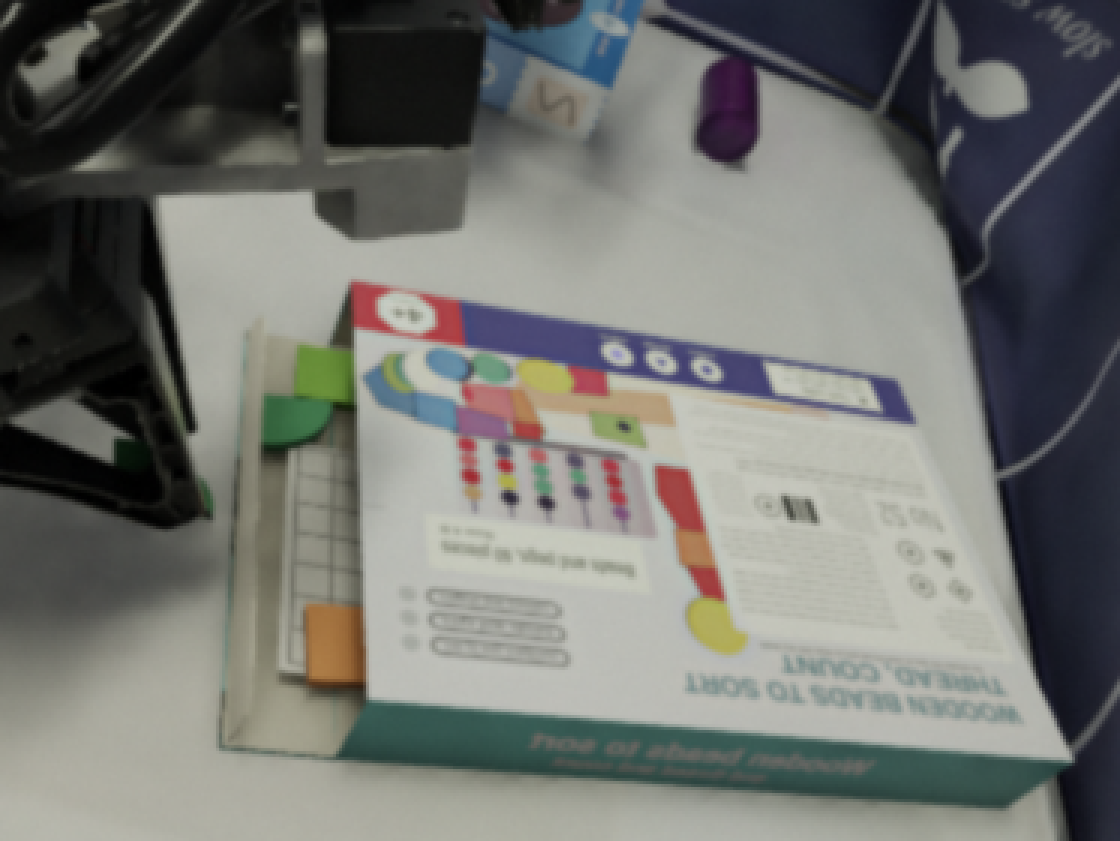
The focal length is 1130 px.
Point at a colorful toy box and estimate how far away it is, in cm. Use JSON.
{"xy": [499, 608], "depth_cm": 31.8}
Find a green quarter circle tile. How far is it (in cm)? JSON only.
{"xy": [286, 431], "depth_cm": 36.9}
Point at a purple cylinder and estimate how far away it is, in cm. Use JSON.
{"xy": [737, 124], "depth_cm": 56.8}
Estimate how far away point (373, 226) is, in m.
0.230
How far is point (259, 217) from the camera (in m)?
0.451
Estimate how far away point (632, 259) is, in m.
0.508
